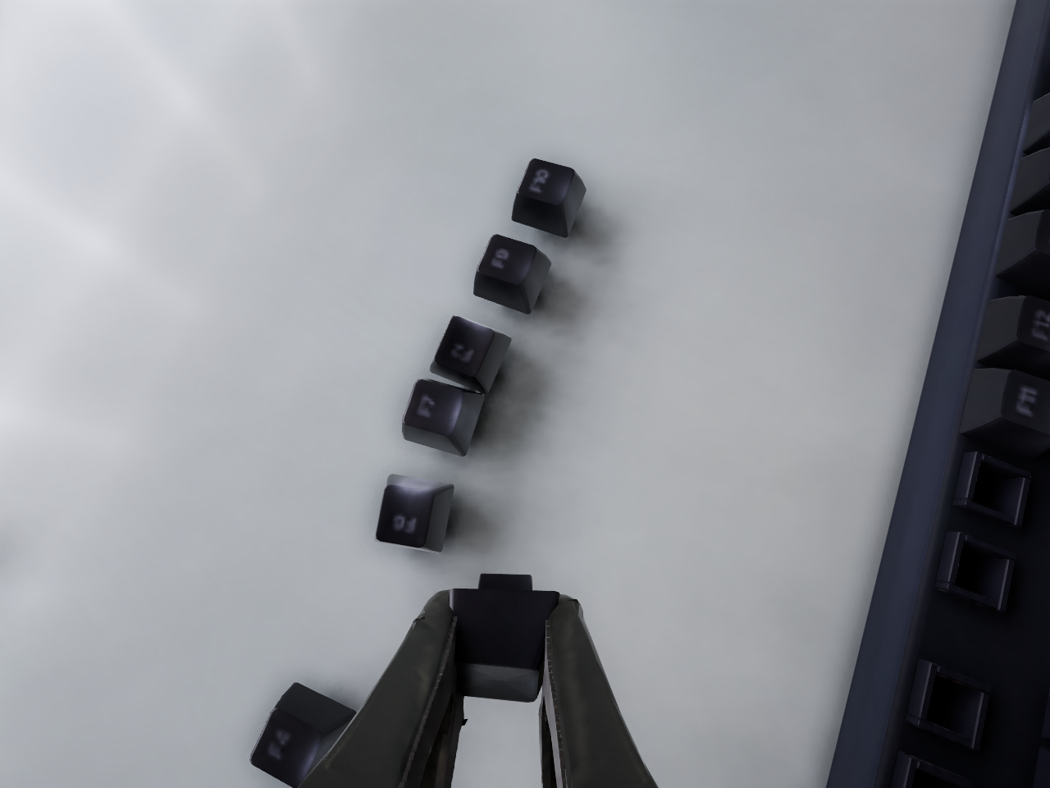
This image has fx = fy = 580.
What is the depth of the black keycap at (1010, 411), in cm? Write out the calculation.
Physical size ≈ 1.9 cm
Edge pixels: (1002, 450), (1019, 371)
Size in pixels = √((1019 − 1002)² + (450 − 371)²) = 81 px
Depth = focal length × physical size ÷ size in pixels = 580 × 1.9 ÷ 81 = 13.6 cm
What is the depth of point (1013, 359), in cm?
13.5
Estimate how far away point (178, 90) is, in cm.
18.7
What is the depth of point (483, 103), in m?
0.18
